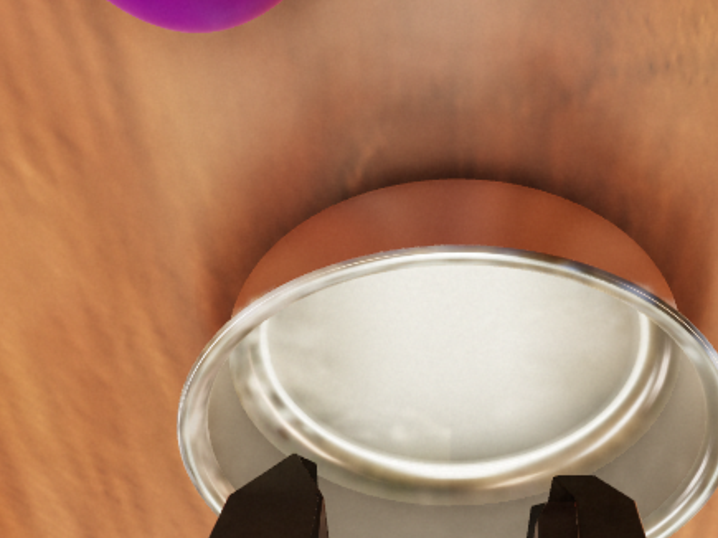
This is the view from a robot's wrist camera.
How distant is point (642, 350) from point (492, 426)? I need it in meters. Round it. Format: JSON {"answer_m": 0.04}
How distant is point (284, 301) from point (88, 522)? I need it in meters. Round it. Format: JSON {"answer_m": 0.13}
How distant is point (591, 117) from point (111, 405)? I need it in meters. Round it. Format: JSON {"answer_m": 0.12}
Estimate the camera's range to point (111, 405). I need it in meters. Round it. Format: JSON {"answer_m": 0.20}
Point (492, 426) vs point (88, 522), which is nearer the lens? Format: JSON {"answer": "point (492, 426)"}
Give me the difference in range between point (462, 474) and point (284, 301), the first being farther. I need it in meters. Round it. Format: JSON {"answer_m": 0.07}
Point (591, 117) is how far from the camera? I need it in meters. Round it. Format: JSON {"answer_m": 0.15}
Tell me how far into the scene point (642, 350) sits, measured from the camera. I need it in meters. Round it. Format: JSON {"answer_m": 0.18}
